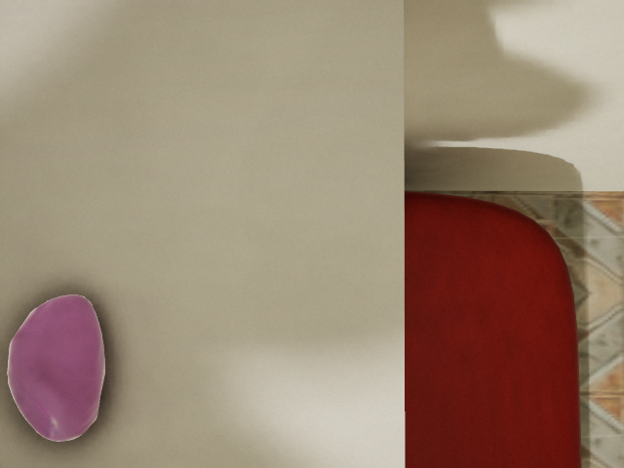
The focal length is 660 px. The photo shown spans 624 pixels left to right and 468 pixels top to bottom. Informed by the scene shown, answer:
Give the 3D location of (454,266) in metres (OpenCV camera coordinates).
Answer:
(0.141, 0.032, 0.652)

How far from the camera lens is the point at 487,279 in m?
0.653

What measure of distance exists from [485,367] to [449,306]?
68 mm

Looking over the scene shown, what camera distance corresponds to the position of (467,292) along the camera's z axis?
0.650 m

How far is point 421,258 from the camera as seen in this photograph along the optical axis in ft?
2.136

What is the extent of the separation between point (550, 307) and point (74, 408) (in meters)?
0.575

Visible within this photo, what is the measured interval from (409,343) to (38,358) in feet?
1.667

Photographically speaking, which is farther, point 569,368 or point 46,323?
point 569,368

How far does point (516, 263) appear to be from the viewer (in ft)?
2.163

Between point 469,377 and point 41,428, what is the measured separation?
526mm

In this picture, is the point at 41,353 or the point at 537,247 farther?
the point at 537,247

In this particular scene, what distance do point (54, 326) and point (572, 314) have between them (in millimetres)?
606

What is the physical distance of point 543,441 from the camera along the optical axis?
64.7 centimetres

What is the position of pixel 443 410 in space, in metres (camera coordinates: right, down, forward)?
(0.127, 0.171, 0.638)

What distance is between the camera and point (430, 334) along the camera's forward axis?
0.643 m

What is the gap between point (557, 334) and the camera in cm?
66.0

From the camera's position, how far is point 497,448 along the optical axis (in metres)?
0.639

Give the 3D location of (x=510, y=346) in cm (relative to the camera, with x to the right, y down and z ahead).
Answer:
(19.5, 11.1, 64.9)

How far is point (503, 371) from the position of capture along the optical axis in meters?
0.646

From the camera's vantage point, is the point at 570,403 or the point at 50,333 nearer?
the point at 50,333

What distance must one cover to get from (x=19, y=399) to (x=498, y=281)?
0.549 m
